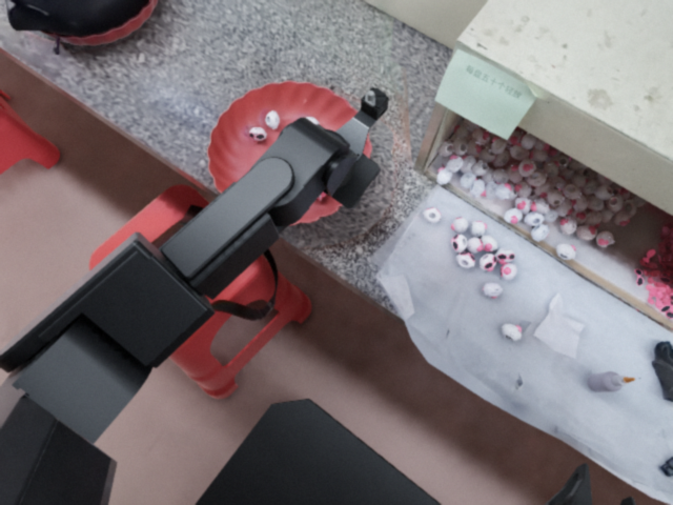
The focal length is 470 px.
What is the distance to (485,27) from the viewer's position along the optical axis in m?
0.509

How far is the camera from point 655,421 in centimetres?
64.7

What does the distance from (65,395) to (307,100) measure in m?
0.566

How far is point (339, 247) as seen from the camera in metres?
0.727

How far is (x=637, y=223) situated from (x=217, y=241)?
0.645 metres

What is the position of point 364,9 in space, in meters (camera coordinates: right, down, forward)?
(0.052, -0.452, 0.878)

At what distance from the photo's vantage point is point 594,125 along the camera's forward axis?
484 millimetres

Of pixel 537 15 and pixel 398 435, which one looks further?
pixel 398 435

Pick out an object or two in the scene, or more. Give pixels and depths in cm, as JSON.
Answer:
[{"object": "white tissue scrap", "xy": [555, 337], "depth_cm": 68.1}, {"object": "red stool", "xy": [289, 296], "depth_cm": 121.3}, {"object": "glue bottle", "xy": [603, 385], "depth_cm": 62.1}, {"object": "green note", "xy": [480, 103], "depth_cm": 53.9}]

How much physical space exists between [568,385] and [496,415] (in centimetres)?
72.6

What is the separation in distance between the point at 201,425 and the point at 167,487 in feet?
0.567

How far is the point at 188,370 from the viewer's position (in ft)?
3.521

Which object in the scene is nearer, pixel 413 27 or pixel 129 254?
pixel 129 254

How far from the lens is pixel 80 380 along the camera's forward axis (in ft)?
1.354

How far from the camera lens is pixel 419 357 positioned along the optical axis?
137.4 cm

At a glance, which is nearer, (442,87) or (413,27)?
(442,87)

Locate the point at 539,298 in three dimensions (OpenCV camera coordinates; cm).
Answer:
(30.3, 6.8, 70.1)

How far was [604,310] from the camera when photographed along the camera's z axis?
69.6 centimetres
